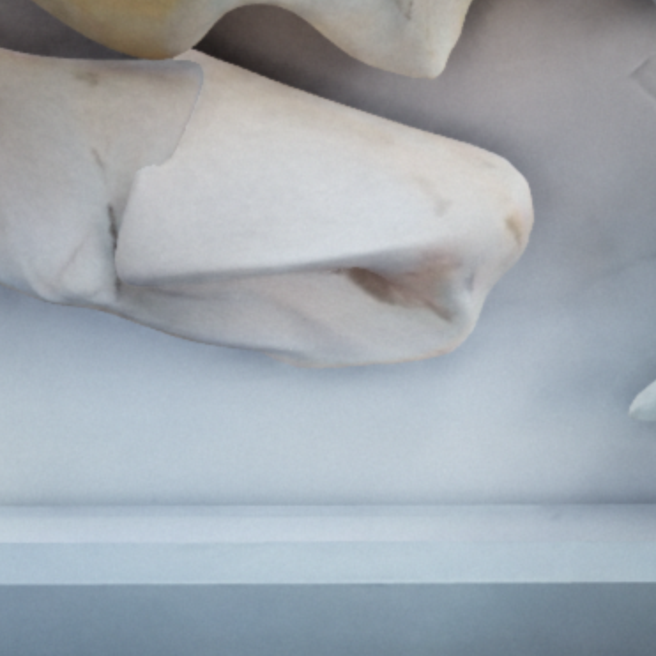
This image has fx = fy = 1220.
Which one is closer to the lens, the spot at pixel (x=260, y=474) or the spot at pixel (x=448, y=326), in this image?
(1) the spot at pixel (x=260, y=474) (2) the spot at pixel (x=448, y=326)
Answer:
2
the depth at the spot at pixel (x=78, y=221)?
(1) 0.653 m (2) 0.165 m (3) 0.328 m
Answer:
3
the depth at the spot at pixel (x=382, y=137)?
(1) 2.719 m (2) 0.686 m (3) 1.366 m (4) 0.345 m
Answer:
4
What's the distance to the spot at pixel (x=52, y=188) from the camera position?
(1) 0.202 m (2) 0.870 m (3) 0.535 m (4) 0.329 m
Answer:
4
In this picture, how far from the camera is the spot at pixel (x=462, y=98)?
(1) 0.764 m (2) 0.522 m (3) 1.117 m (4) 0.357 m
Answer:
4
